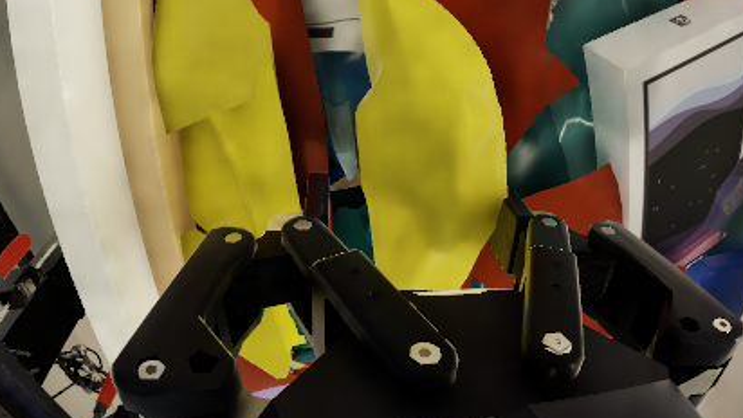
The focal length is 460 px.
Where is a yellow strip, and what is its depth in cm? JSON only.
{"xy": [415, 76], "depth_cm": 13.1}
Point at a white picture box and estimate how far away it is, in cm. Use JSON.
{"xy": [650, 72], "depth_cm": 15.0}
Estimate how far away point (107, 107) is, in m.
0.144
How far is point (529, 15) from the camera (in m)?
0.152
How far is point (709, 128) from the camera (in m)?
0.174
